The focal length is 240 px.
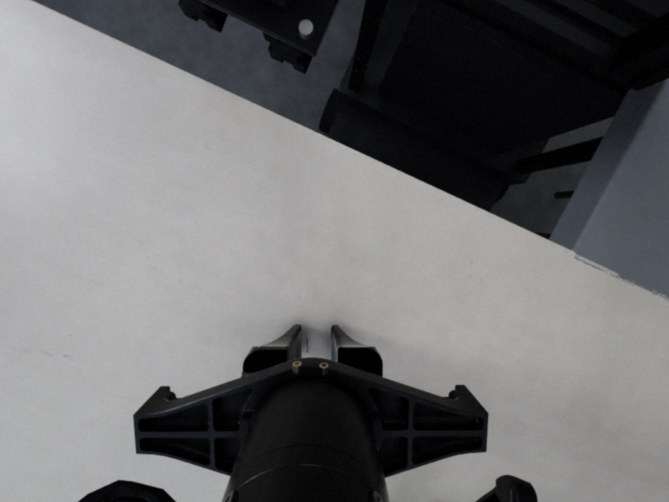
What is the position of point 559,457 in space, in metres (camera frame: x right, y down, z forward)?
(0.198, 0.182, 0.240)

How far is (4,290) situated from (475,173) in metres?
0.930

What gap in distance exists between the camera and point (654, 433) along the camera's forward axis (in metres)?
0.240

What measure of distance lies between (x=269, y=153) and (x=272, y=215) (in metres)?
0.048

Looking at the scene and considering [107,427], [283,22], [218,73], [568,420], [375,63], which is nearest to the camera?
[283,22]

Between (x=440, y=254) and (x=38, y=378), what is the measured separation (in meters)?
0.357

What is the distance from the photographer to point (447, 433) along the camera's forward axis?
12.1 centimetres

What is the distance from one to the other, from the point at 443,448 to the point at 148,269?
229 millimetres

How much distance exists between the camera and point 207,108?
0.176 metres

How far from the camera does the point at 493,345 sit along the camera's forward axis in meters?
0.219

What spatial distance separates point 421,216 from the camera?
199 millimetres

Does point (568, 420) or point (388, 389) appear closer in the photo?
point (388, 389)

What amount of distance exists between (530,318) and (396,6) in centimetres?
80.4

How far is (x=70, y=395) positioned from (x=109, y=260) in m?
0.126

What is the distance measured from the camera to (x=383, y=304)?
0.209m

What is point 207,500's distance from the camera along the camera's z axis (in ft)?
0.750

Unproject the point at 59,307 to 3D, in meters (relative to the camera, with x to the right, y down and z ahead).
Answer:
(-0.230, 0.046, 0.194)

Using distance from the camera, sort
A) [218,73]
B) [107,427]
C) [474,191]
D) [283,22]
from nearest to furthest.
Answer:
[283,22] → [107,427] → [474,191] → [218,73]

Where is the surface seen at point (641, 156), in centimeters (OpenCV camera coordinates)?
(24.0, -7.6, 20.1)

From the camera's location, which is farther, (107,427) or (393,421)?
(107,427)

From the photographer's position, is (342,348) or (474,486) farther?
(474,486)

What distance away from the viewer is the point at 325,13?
0.144 metres

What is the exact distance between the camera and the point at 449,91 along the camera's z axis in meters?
0.527
